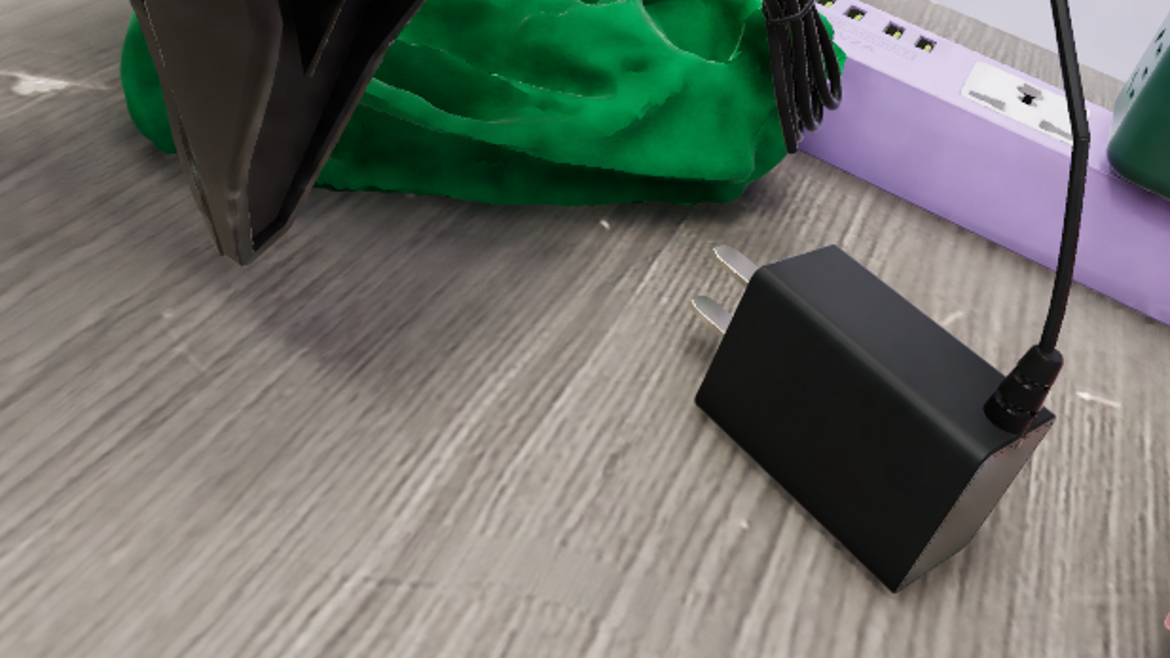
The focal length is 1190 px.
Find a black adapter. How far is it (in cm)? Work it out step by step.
Pixel: (873, 467)
Endpoints: (717, 349), (1008, 487)
Span in the image = sqrt((1008 - 717)^2 + (487 - 349)^2) = 322 px
Physical span: about 5.4 cm
Distance = focal length * physical span / span in the image = 1190 * 5.4 / 322 = 20.0 cm
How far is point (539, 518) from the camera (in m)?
0.195
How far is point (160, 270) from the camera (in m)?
0.219
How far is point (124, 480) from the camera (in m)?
0.178
